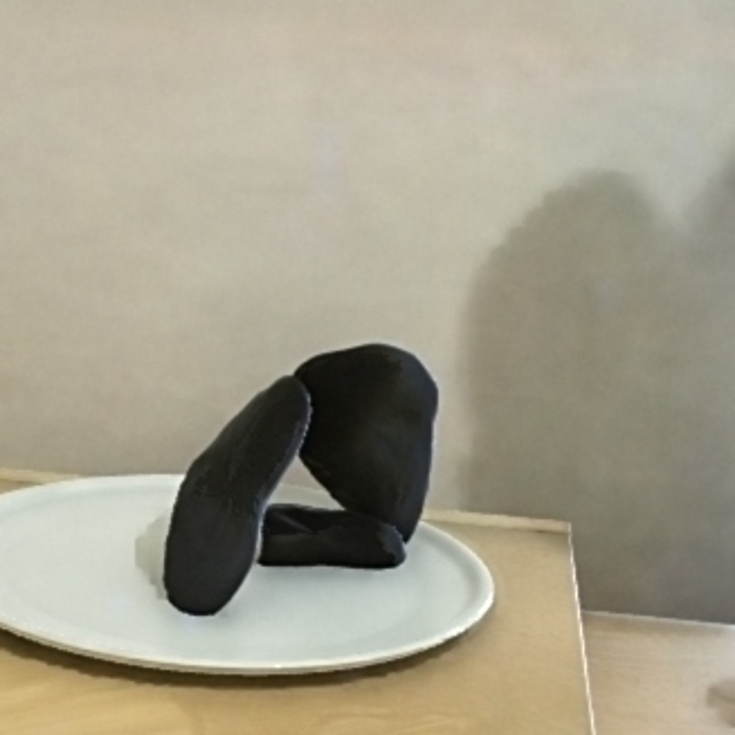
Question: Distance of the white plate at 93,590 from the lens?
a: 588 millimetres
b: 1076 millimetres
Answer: b: 1076 millimetres

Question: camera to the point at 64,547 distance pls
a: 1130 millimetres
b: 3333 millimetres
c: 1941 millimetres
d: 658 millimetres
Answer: a: 1130 millimetres

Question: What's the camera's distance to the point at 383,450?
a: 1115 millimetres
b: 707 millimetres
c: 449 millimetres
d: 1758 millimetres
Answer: a: 1115 millimetres

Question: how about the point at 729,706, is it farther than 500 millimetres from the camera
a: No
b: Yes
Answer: b: Yes

